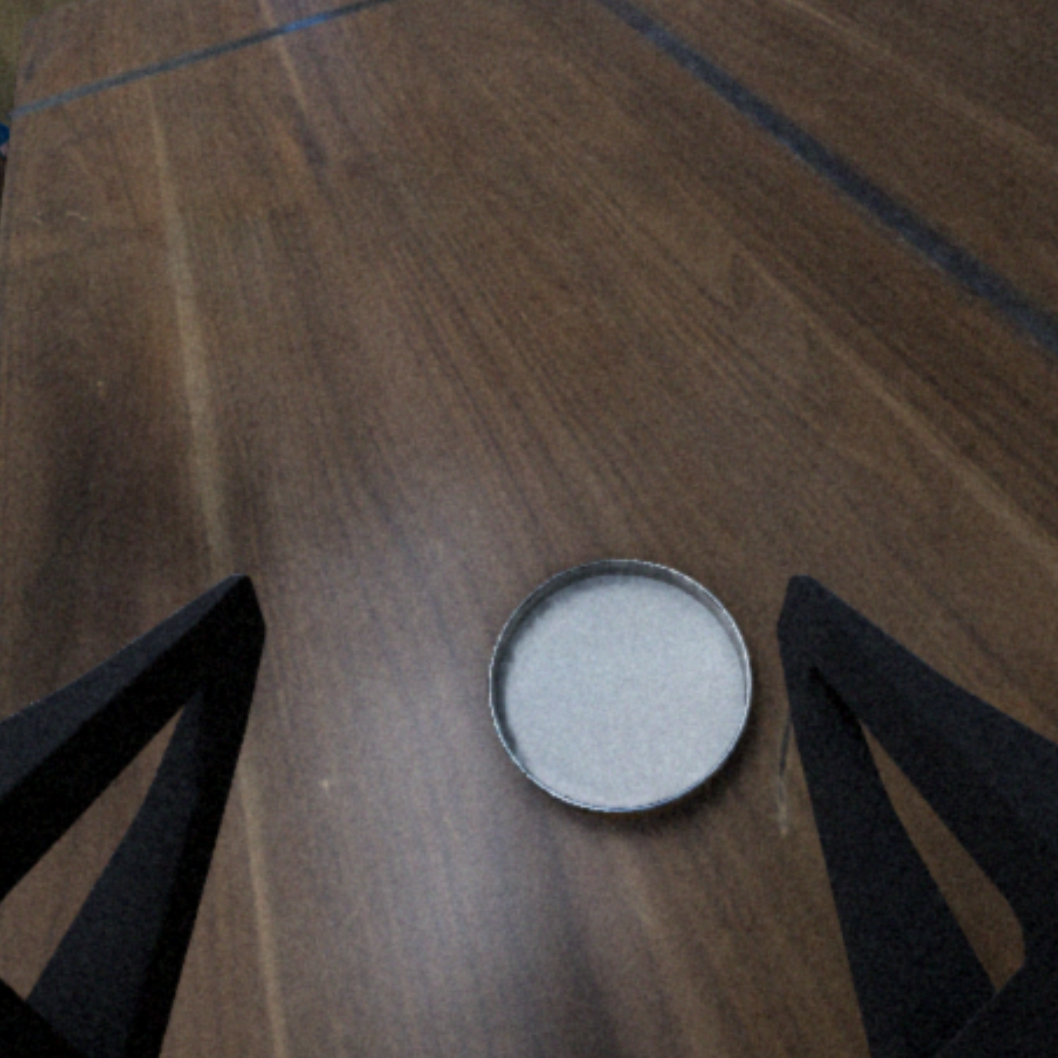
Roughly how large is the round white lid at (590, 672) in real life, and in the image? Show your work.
Real span ≈ 8.6 cm
Endpoints: (503, 629), (737, 746)
Span in pixels = √((737 − 503)² + (746 − 629)²) = 262 px
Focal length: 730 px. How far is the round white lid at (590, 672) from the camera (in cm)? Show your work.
Distance from the camera = focal length × real span / span in pixels = 730 × 8.6 / 262 = 24.0 cm
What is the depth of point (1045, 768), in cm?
7.1
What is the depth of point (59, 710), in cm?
8.1
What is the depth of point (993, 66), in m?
0.434
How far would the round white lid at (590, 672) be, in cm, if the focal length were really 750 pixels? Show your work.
Distance from the camera = focal length × real span / span in pixels = 750 × 8.6 / 262 = 24.6 cm
